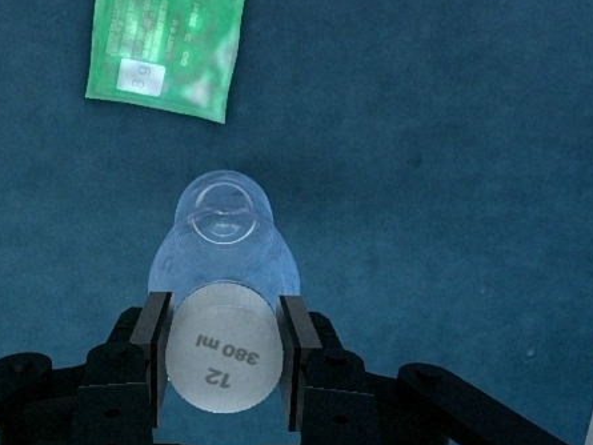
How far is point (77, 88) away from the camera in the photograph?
0.352 meters

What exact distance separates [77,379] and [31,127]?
0.984 ft

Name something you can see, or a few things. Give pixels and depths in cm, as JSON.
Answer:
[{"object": "clear bottle", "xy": [228, 221], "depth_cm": 17.9}, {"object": "green packet", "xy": [195, 36], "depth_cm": 34.7}]

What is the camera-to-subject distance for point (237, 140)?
37.5 centimetres

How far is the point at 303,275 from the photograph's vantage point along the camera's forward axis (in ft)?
1.326

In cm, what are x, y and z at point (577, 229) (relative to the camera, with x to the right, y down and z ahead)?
(20.4, 0.6, 42.2)

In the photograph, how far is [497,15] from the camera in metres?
0.378

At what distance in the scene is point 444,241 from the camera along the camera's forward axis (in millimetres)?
412

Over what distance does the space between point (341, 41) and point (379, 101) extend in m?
0.048

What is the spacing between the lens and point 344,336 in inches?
16.55

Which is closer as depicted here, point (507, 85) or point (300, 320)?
point (300, 320)

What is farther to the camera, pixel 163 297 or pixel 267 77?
pixel 267 77

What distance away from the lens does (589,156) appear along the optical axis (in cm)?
41.0

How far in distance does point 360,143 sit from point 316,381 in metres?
0.296

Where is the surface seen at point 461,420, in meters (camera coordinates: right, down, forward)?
(0.029, 0.035, 0.098)

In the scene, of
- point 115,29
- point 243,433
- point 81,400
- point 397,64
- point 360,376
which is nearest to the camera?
point 81,400

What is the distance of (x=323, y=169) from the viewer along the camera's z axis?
38.7 centimetres

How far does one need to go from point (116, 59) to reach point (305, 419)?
31.8cm
